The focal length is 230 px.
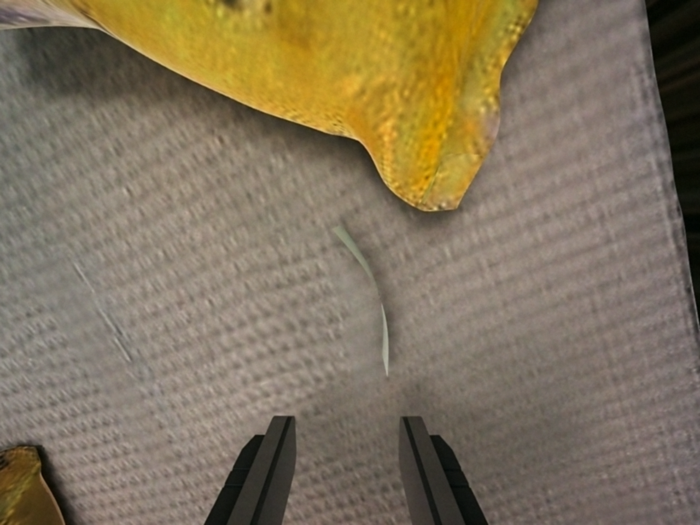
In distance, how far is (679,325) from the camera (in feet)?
0.391

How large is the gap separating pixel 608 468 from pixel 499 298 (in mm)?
131

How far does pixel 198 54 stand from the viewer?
69mm

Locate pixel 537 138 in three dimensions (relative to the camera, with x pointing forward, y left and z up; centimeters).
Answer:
(10.6, -8.8, 5.8)

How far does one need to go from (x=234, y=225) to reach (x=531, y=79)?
0.154 m

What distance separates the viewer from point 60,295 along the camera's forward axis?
0.405 feet

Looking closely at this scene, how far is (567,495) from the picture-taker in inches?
5.49

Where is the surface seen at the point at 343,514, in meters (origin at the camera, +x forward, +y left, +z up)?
(0.145, 0.004, -0.162)

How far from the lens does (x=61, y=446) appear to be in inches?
5.54

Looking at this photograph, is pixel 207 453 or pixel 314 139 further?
pixel 207 453

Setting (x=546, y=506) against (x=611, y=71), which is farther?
(x=546, y=506)

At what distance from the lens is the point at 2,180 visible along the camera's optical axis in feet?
0.373

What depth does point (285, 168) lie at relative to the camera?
11.0 cm

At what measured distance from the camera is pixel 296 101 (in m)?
0.075

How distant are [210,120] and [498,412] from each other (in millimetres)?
217

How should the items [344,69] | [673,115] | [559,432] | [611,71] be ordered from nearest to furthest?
[344,69], [611,71], [559,432], [673,115]

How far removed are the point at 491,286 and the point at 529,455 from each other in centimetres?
11.0

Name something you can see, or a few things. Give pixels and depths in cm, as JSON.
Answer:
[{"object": "pale curved strip", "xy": [352, 244], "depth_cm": 10.7}]
